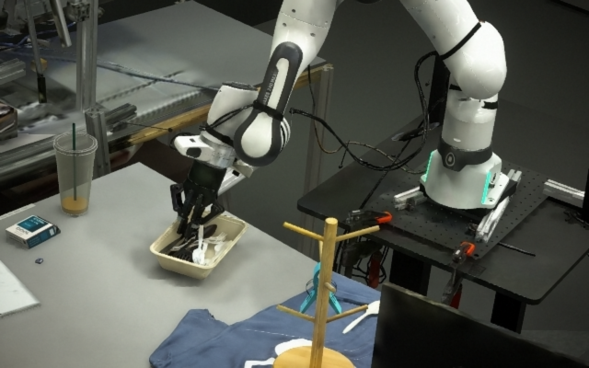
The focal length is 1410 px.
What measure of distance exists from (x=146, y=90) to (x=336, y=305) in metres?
1.306

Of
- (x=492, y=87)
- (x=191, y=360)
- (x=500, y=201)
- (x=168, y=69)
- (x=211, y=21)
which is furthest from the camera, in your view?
(x=211, y=21)

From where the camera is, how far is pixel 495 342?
1.994 metres

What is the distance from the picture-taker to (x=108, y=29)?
4.153 meters

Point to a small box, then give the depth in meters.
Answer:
(34, 225), 3.090 meters

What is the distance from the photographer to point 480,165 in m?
3.117

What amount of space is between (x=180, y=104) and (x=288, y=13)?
35.51 inches

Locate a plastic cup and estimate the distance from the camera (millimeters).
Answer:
(79, 170), 3121 millimeters

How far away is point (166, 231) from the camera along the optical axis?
10.040 ft

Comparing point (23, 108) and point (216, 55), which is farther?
point (216, 55)

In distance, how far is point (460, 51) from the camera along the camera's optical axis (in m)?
2.948

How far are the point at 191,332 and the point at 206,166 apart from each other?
389 mm

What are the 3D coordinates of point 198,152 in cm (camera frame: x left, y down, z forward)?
(20.4, -6.7, 299.0)

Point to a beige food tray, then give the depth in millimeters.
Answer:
[198,270], 2975 millimeters

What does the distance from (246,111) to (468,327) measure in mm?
1094

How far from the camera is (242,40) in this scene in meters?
4.196

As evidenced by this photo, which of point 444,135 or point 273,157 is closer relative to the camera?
point 273,157

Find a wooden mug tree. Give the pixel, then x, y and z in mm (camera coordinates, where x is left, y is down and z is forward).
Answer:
[317,359], at (-43, 336, 2704)

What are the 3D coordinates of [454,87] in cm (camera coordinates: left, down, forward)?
(-34.9, -21.0, 308.8)

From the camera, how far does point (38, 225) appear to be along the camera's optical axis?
309.1 cm

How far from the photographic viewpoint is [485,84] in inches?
115.31
